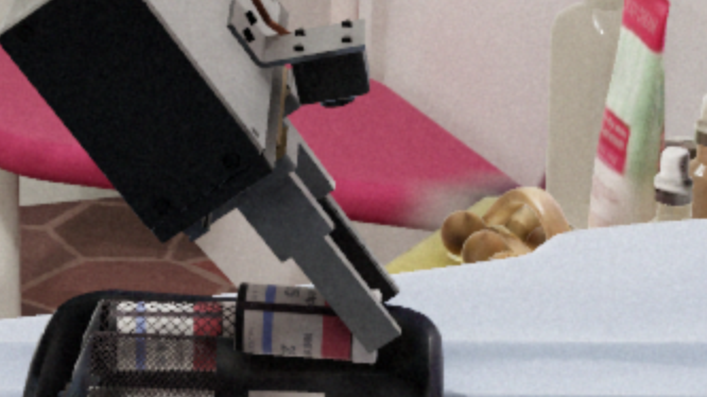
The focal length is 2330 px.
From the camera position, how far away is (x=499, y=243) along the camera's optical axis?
1455 millimetres

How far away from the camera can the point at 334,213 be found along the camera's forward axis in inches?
32.08

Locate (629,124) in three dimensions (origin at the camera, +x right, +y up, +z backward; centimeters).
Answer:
(16.6, 4.5, -140.8)

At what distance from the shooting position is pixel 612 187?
1.426 m

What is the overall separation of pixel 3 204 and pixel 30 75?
156.3 cm

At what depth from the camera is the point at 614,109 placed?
1423 mm

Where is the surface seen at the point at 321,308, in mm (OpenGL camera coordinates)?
(-11, -38, -808)

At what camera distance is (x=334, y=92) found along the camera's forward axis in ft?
2.535

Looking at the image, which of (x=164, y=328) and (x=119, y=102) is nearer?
(x=119, y=102)

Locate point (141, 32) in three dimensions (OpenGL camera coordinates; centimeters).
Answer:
(-6.3, 4.9, -69.6)

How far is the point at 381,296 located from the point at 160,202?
0.131 m

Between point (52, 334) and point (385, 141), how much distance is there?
132.8cm

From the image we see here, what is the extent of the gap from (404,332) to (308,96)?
131mm

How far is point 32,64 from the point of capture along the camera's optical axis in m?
0.701

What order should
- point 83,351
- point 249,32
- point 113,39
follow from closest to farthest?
point 113,39 → point 249,32 → point 83,351

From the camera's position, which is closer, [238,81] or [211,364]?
[238,81]

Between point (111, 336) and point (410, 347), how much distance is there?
113 millimetres

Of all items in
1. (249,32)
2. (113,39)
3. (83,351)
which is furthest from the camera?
(83,351)

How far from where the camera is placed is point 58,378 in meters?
0.854

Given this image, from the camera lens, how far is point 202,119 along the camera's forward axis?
2.320 feet

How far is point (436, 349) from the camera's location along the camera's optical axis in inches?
32.85

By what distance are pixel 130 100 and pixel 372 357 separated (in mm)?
155
